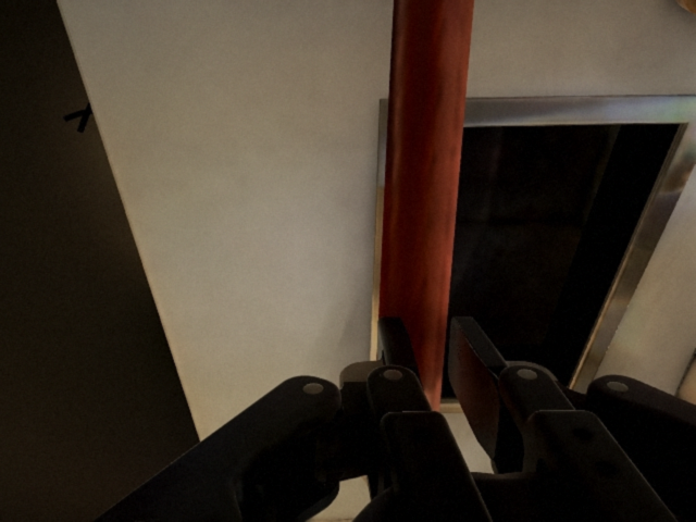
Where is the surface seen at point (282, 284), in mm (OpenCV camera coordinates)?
(-45, 16, 365)

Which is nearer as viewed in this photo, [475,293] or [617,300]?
[617,300]

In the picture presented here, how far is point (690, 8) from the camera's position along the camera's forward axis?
0.24m

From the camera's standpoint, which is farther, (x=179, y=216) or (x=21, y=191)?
(x=21, y=191)

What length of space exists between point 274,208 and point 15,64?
1.14 metres

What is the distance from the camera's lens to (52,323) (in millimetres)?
1666

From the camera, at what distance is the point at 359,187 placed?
12.46 inches

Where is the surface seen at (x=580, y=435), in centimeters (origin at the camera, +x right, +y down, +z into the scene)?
(4.0, 3.0, 9.2)

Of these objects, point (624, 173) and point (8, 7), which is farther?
point (8, 7)

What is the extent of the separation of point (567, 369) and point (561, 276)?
0.23 m

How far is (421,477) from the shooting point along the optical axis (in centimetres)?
8.1

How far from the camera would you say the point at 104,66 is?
0.27 m

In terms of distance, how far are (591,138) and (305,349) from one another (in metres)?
0.48

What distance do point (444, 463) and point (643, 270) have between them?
1.099 feet

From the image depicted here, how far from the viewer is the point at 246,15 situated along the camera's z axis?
253 millimetres

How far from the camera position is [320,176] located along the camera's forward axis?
1.020 ft

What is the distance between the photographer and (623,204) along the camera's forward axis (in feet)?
1.17
